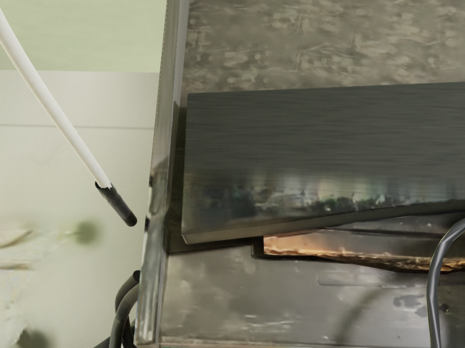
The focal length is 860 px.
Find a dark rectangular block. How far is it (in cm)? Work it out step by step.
Location: (238, 153)
Edges: (320, 87), (326, 226)
Size in the image = sqrt((326 - 320)^2 + (226 - 87)^2) = 139 px
Real size ≈ 10.6 cm
Distance = focal length * real size / size in the image = 860 * 10.6 / 139 = 65.6 cm
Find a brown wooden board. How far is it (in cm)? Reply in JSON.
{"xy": [316, 243], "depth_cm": 64.1}
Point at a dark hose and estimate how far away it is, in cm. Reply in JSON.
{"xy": [119, 315], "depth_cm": 75.1}
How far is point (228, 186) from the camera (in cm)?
63.3
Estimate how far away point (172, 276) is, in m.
0.66
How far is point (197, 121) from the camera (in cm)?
65.4
